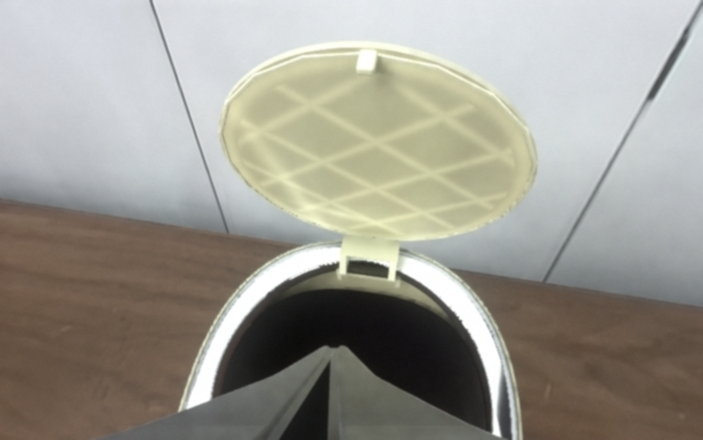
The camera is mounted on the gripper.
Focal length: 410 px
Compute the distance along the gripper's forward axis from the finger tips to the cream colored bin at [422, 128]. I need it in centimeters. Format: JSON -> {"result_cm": 4.1}
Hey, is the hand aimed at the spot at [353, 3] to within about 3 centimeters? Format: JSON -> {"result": false}
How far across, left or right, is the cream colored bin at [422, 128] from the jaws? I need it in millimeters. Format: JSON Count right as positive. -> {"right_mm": 23}
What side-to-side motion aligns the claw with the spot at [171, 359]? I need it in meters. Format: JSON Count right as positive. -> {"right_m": -0.132}
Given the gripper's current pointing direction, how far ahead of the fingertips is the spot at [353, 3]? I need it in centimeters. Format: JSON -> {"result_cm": 27.6}
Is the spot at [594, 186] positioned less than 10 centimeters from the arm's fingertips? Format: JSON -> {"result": false}
